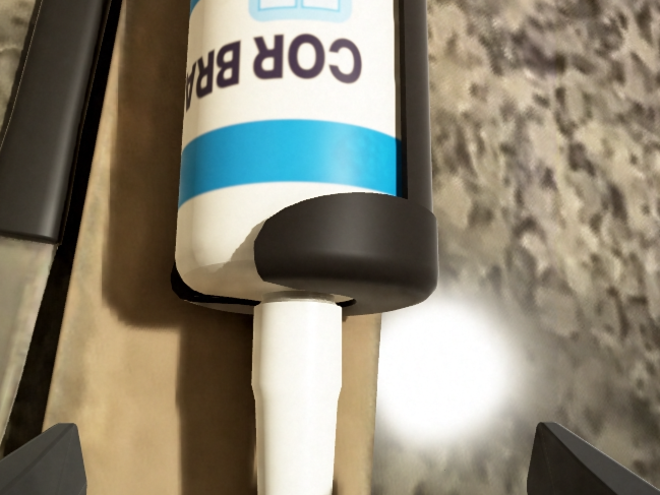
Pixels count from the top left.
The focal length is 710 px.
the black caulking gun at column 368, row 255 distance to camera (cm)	11.5
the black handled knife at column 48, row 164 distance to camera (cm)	16.8
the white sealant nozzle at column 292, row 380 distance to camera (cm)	12.6
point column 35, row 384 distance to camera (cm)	16.6
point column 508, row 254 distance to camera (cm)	20.5
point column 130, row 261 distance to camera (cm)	15.7
